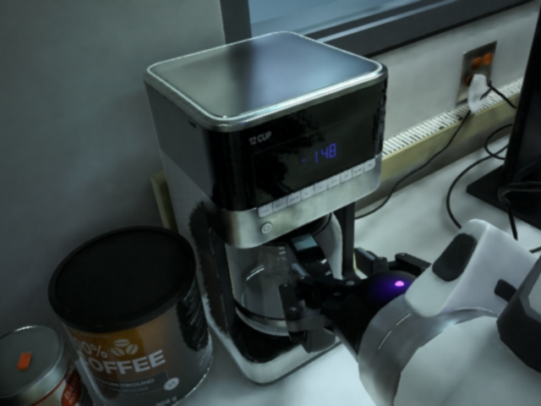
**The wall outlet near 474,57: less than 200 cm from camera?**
Yes.

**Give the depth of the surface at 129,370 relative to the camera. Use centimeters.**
Approx. 53.2 cm.

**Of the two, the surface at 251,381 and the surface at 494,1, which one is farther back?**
The surface at 494,1.

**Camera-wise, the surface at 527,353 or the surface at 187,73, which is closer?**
The surface at 527,353.

